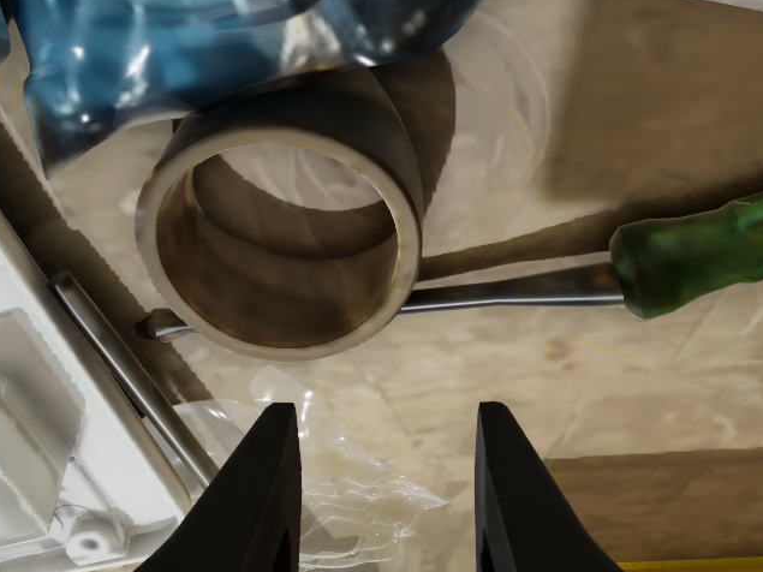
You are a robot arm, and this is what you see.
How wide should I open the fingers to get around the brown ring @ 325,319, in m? The brown ring @ 325,319: about 0.044 metres.
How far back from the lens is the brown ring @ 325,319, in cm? It's roughly 18.5 centimetres from the lens.
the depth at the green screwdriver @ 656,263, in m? Roughly 0.178 metres from the viewpoint.
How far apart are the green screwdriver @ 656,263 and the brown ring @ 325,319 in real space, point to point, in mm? Looks like 54 millimetres.
